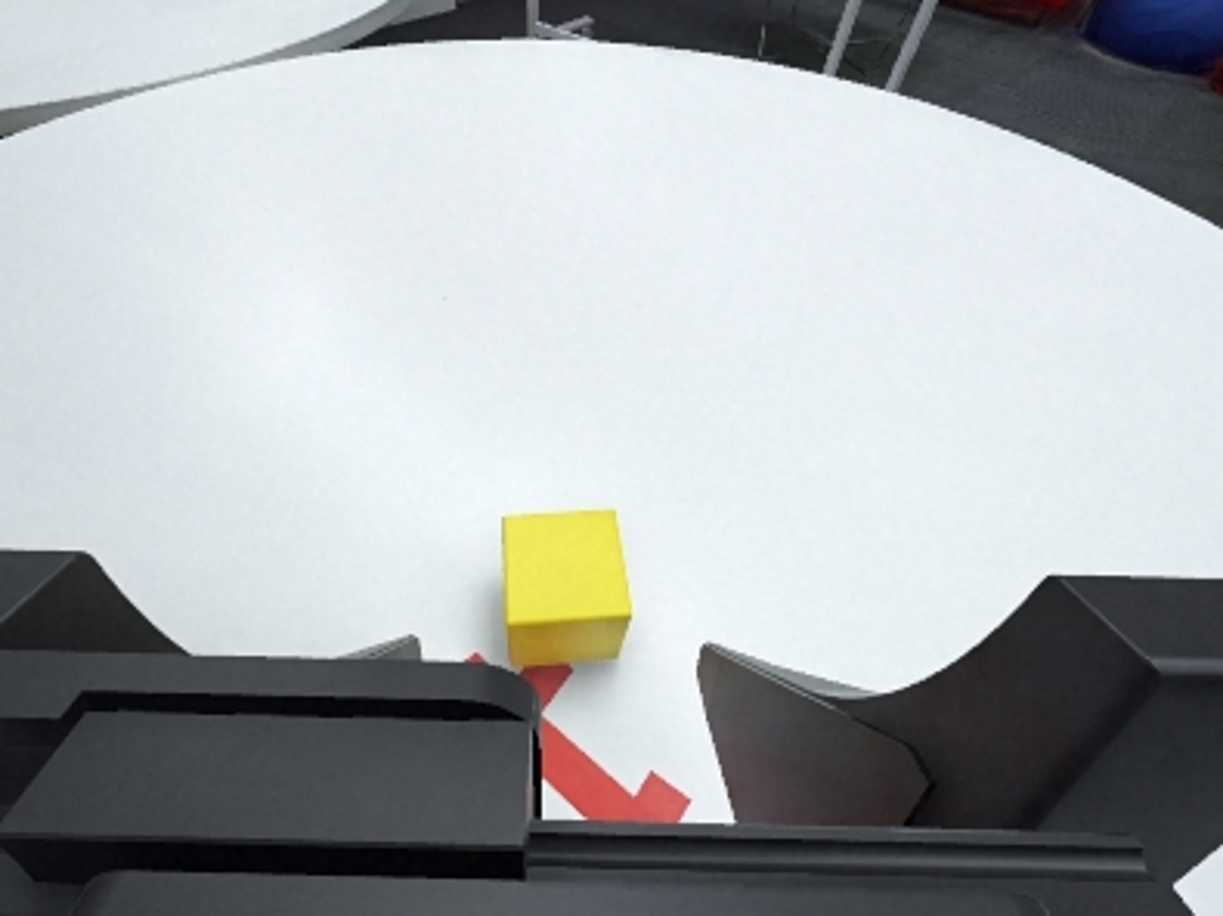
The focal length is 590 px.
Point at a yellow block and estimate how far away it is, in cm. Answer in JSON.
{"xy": [555, 598], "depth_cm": 22.9}
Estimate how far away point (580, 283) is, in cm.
43.3
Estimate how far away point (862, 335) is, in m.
0.407
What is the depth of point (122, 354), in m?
0.373
